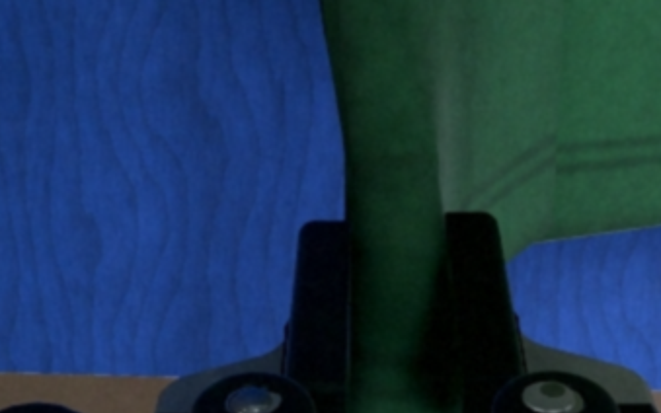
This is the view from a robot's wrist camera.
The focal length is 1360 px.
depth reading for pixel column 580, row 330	31.1cm
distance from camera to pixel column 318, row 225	16.4cm
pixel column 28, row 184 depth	30.4cm
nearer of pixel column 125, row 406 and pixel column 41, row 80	Pixel column 41, row 80
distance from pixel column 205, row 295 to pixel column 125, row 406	14.1cm
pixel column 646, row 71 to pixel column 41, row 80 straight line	12.9cm
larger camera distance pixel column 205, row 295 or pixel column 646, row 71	Pixel column 205, row 295
